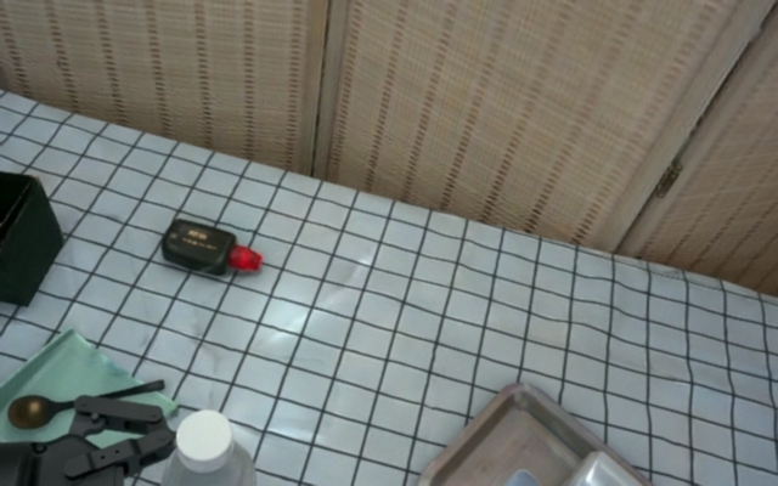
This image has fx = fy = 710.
<question>What is the distance between the camera and the dark small bottle near [207, 248]?
(1) 36 centimeters (2) 166 centimeters (3) 78 centimeters (4) 17 centimeters</question>
<answer>3</answer>
<question>Tell me how wide the dark small bottle near [207, 248] is.
(1) 3 centimeters (2) 5 centimeters</question>
<answer>2</answer>
<question>Tell me the actual length of the dark small bottle near [207, 248].
(1) 5 centimeters (2) 2 centimeters (3) 7 centimeters (4) 4 centimeters</question>
<answer>3</answer>
